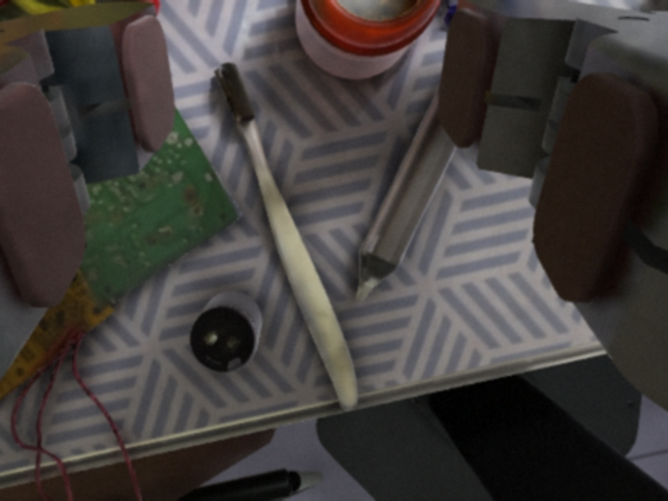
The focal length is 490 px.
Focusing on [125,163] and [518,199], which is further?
[518,199]

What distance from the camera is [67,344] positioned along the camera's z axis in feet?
0.844

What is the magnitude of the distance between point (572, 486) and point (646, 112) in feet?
1.908

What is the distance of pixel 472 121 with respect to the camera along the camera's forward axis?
11.6cm

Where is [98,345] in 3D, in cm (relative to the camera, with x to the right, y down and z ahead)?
(-13.6, 5.5, 27.0)

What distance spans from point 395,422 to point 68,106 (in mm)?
862

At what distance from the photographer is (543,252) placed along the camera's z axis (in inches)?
3.20

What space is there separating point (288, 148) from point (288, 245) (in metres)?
0.054

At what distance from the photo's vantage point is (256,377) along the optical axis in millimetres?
281

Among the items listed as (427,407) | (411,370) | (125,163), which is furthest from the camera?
(427,407)

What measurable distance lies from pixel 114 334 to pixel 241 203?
0.105 metres

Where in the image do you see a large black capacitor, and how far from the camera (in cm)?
(219, 333), 23.6 cm

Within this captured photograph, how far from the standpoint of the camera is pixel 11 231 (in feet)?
0.189

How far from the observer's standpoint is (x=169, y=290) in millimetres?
270

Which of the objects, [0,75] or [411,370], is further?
[411,370]

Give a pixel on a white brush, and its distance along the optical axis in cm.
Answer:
(341, 380), 27.3 cm

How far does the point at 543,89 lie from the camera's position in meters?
0.105

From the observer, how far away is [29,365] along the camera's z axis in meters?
0.263

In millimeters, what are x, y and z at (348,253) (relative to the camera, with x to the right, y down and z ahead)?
(8, 2, 278)
